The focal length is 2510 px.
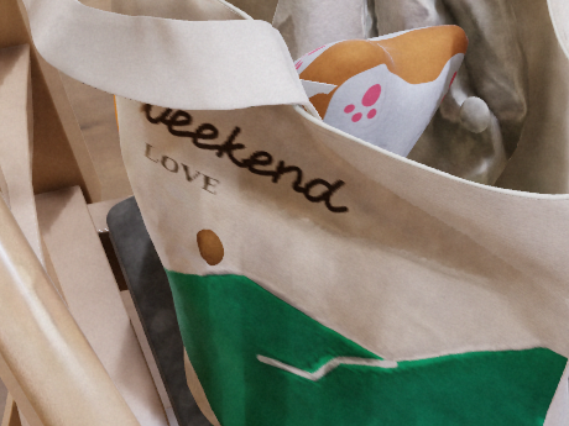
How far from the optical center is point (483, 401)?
1005 millimetres

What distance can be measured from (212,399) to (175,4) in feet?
0.90

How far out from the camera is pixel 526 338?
3.184ft

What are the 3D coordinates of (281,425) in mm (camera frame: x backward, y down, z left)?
(-1114, 94, 1)

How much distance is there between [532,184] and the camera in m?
1.13

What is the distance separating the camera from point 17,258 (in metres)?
0.77

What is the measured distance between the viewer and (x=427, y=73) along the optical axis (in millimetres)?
1049

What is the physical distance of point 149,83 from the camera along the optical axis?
2.984 ft

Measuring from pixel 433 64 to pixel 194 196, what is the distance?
0.12 metres

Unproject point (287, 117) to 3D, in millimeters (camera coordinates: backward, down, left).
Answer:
(-954, -36, -1)

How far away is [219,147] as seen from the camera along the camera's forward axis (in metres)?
0.99

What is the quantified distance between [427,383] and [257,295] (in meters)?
0.09

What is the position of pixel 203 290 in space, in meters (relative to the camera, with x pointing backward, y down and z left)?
(-1.081, 0.034, 0.035)

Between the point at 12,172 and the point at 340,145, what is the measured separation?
0.30 m

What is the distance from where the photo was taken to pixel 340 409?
42.00 inches

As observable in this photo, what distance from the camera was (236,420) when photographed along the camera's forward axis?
1149 mm

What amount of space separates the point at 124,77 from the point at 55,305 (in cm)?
17.1
